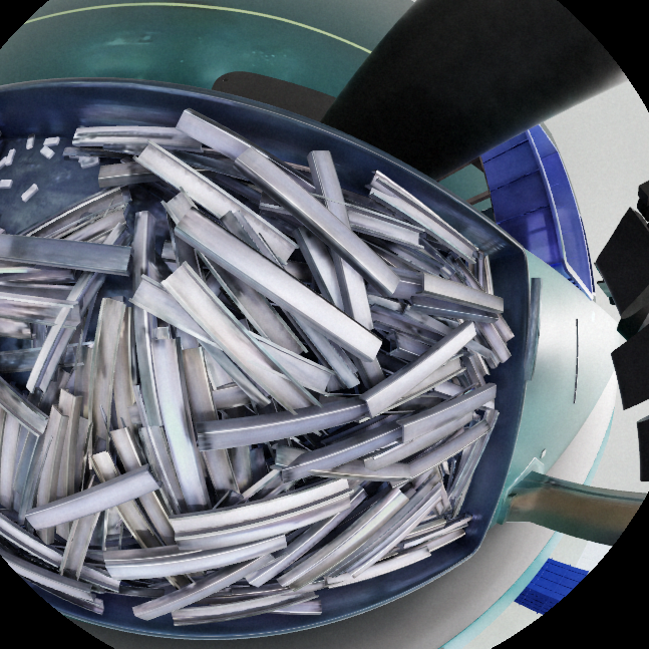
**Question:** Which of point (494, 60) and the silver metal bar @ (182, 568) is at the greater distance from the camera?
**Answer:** For point (494, 60) versus the silver metal bar @ (182, 568), the deeper object is point (494, 60).

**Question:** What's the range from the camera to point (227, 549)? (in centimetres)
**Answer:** The depth at point (227, 549) is 8.0 cm.

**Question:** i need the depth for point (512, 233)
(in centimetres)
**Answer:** Relative to the camera, point (512, 233) sits at a depth of 47.6 cm.

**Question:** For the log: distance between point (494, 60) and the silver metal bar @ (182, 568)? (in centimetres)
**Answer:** Measured in 3D, the distance from point (494, 60) to the silver metal bar @ (182, 568) is 33.5 cm.

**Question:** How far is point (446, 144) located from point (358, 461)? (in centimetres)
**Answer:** Point (446, 144) and point (358, 461) are 26.2 cm apart.

